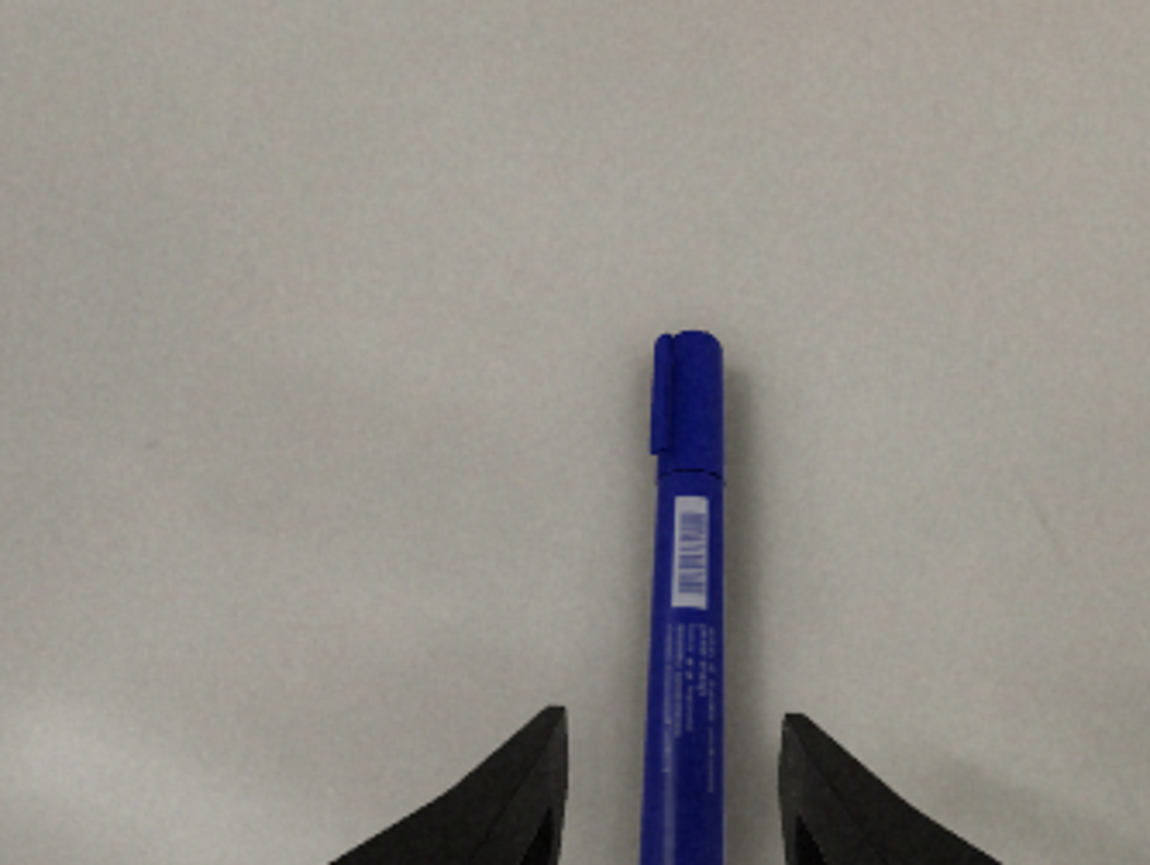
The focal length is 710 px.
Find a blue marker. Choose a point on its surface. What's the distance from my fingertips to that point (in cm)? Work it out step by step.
Where the fingertips would meet: pixel (673, 741), depth ≈ 11.0 cm
Blue marker: pixel (690, 746), depth ≈ 13.9 cm
Forward = object depth - fingertip depth = 13.9 - 11.0 = 2.9 cm
Right of the fingertips ≈ 0.5 cm
Down from the fingertips ≈ 1.1 cm
Total distance = √(forward² + right² + down²) = √(2.9² + 0.5² + 1.1²) = 3.1 cm
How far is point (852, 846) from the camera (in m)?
0.07
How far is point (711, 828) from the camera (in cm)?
13.4
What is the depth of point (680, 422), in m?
0.17
